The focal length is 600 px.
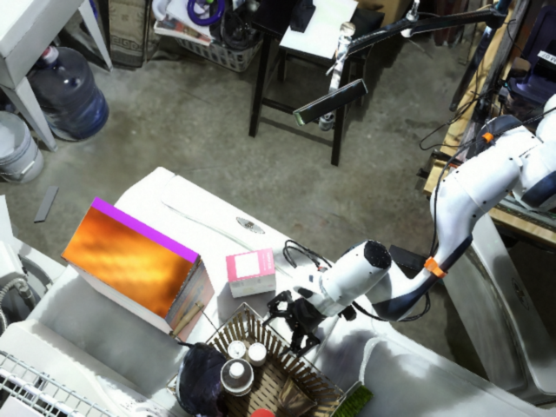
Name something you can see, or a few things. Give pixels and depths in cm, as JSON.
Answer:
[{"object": "basket", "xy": [274, 375], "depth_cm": 145.0}, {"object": "small white capped container", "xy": [254, 351], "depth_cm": 138.5}, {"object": "detergent box", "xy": [137, 264], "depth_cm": 128.3}, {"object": "black stool", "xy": [263, 19], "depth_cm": 222.7}]

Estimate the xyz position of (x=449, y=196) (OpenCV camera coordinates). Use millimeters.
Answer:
(346, -24, 1200)

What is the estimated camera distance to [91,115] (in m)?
2.681

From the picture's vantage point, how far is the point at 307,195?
8.800ft

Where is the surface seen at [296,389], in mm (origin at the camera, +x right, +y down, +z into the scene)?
(42, 411, 1351)

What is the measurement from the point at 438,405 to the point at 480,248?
44.6 centimetres

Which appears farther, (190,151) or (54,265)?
(190,151)

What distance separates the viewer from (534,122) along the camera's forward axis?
6.018 ft

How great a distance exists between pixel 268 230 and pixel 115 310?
46.9cm

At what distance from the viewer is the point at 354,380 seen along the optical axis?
1.472m

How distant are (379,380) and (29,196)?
188.6 cm

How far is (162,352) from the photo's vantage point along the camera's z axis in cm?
148.9

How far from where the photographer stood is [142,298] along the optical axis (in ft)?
4.143

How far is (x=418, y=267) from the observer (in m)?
2.424

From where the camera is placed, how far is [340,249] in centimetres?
257.5

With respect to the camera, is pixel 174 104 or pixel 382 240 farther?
pixel 174 104

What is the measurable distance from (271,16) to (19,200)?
1397 millimetres
